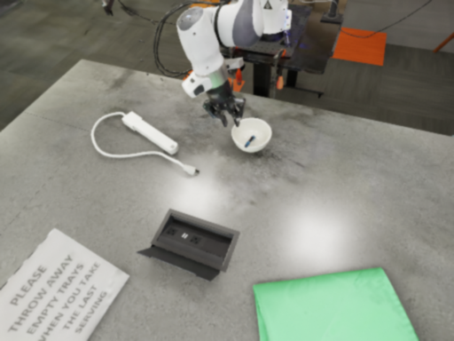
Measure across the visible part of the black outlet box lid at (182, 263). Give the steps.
Physical size ≈ 19.8 cm
Endpoints: (145, 249), (215, 276)
Apparent size = √((215 − 145)² + (276 − 249)²) = 75 px
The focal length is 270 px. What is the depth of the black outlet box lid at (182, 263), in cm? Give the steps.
Distance = focal length × physical size ÷ apparent size = 270 × 19.8 ÷ 75 = 71.3 cm
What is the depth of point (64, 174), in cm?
91.5
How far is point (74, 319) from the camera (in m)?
0.595
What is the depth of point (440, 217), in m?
0.746
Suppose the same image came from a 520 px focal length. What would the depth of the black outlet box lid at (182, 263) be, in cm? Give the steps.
Distance = focal length × physical size ÷ apparent size = 520 × 19.8 ÷ 75 = 137.3 cm
